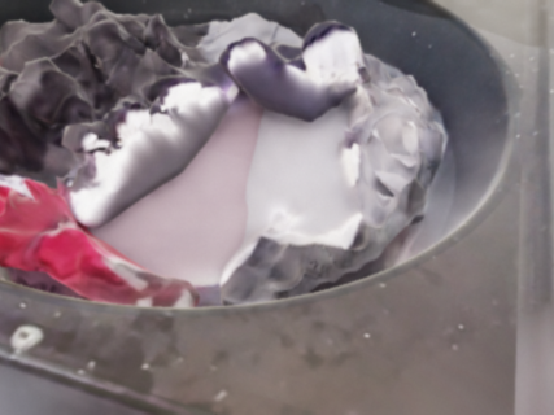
<question>the depth at the red garment located at (46, 218)? In cm, please. Leave out the unit.</question>
<answer>38.9</answer>
<question>What depth does the camera see the grey garment located at (308, 187) at? In cm, please. Leave out the unit.</question>
<answer>45.5</answer>
<question>Of pixel (411, 212) and pixel (443, 197), which lies nearer to the camera?</question>
<answer>pixel (411, 212)</answer>
